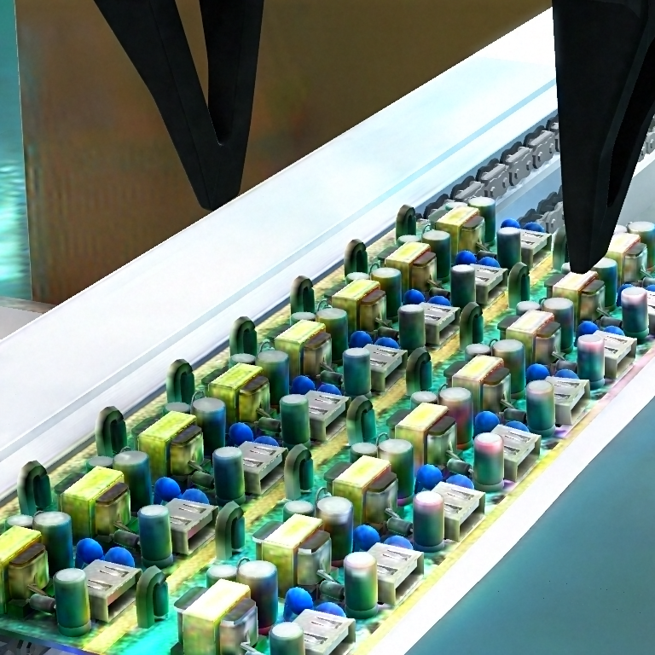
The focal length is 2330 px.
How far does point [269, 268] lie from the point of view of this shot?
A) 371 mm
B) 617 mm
B) 617 mm
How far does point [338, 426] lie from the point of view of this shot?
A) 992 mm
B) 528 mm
B) 528 mm
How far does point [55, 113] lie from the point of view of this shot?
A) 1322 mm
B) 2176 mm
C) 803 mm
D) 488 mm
B) 2176 mm
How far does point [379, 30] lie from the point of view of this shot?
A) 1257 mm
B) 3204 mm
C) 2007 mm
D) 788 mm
C) 2007 mm
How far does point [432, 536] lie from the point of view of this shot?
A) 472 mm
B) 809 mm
A) 472 mm
